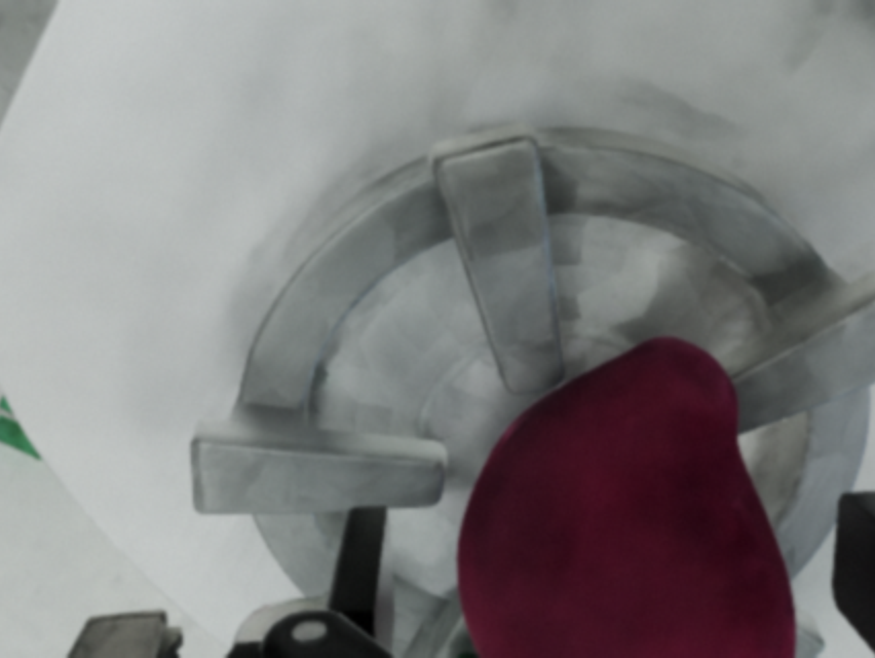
[request] In a straight line, how far is the spot at pixel (13, 163) from the fingertips (inches)?
[reply] 5 inches
[request] If I wanted my jaws lined up with the spot at pixel (167, 116), how far would I slide sideways (inches)?
[reply] left by 3 inches
[request] To have my jaws aim straight at the spot at pixel (167, 116), which way in my camera view: up or down?
[reply] up
[request] Tell me the horizontal and vertical moves to align the end effector with the spot at pixel (619, 27). Report lengths in inches.
[reply] right by 0 inches / up by 3 inches
